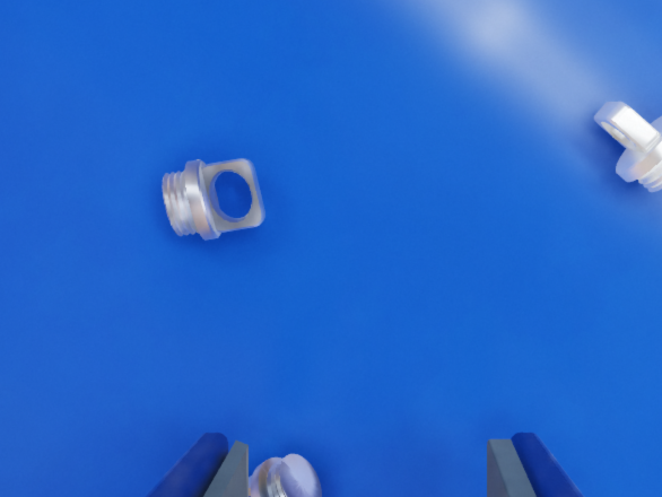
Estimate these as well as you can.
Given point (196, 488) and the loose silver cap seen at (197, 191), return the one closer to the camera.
point (196, 488)
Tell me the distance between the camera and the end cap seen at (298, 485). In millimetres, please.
138
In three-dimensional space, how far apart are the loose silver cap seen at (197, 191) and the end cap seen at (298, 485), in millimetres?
50
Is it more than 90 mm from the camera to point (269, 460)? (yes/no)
yes
